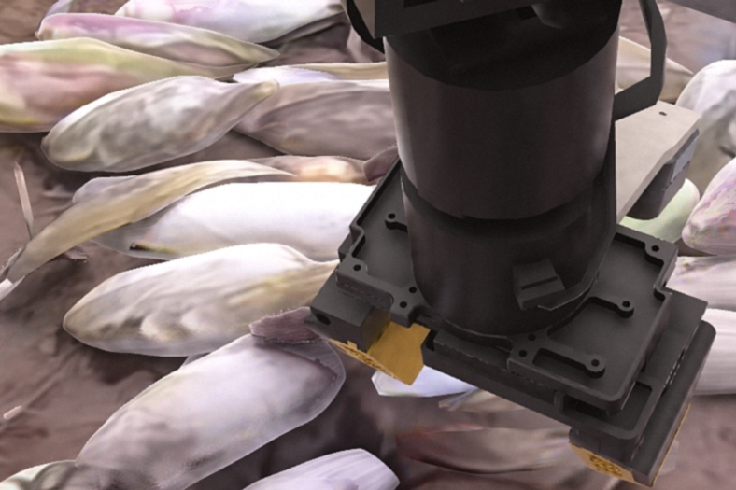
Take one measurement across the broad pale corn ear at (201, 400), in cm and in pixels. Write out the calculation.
Physical size ~ 5.5 cm
Edges: (181, 367), (236, 460)
Size in the image = sqrt((236 - 181)**2 + (460 - 367)**2) = 108 px
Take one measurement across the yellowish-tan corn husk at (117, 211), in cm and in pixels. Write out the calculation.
Physical size ~ 15.4 cm
Edges: (22, 249), (250, 161)
Size in the image = sqrt((250 - 22)**2 + (249 - 161)**2) = 244 px
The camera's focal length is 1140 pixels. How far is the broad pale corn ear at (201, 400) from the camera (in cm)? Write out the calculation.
Depth = focal length * physical size / size in the image = 1140 * 5.5 / 108 = 58.1 cm
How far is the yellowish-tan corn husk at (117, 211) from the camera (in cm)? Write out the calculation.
Depth = focal length * physical size / size in the image = 1140 * 15.4 / 244 = 72.0 cm
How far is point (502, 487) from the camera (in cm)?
59.1
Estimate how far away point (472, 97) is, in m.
0.259
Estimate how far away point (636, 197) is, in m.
0.361
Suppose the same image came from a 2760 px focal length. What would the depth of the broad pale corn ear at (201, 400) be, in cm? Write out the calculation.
Depth = focal length * physical size / size in the image = 2760 * 5.5 / 108 = 140.6 cm
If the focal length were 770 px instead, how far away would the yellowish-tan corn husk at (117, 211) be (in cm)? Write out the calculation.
Depth = focal length * physical size / size in the image = 770 * 15.4 / 244 = 48.6 cm
